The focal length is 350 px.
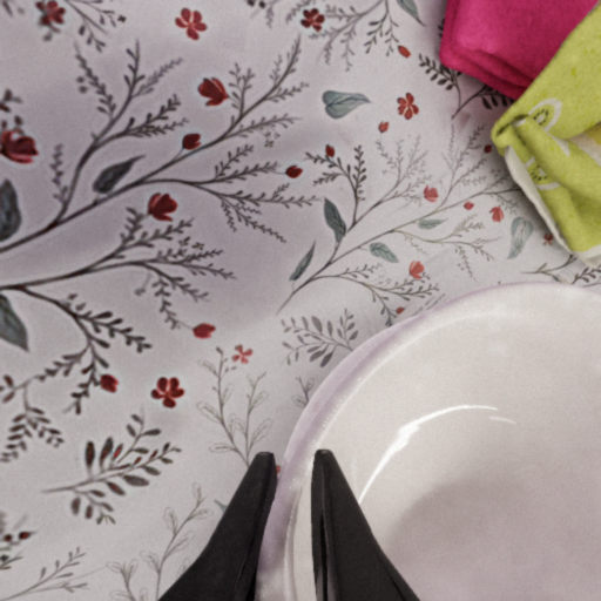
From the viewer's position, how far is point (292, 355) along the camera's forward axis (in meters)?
0.219

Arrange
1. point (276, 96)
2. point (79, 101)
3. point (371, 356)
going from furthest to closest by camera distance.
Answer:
point (276, 96), point (79, 101), point (371, 356)

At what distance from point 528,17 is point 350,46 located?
0.116m

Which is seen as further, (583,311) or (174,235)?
(174,235)

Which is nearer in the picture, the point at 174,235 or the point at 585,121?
the point at 174,235

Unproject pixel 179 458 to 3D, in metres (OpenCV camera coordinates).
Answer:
(-0.070, 0.091, 0.202)

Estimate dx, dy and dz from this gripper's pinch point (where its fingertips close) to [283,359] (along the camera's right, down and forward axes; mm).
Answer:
(-9, -9, 120)

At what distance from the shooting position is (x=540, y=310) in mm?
81

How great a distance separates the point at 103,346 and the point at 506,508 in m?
0.198

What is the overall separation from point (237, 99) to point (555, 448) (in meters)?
0.229

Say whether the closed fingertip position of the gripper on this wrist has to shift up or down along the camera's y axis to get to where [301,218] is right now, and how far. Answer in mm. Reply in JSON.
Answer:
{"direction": "up", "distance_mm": 97}

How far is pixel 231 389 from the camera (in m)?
0.210

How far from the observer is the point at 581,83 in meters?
0.203

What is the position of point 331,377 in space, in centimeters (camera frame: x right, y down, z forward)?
(0.7, 1.8, 8.3)

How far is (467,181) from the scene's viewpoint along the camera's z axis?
0.823 ft

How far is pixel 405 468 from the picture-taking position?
125 millimetres

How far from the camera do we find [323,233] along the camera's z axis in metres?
0.224

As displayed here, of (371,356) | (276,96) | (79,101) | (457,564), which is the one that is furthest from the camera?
(276,96)

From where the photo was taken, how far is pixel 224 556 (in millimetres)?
60

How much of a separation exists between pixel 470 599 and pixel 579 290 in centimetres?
10.4

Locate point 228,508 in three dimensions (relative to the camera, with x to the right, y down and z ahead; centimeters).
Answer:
(-1.5, 4.3, 7.4)

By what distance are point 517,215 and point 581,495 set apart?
0.683ft

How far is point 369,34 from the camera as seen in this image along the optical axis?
231 millimetres

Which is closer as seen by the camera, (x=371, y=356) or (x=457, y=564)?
(x=371, y=356)

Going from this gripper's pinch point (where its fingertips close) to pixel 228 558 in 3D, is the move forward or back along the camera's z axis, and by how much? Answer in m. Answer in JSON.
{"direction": "back", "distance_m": 0.038}

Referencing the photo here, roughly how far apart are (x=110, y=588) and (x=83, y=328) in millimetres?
144

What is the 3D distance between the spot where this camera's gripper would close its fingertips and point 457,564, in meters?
0.072
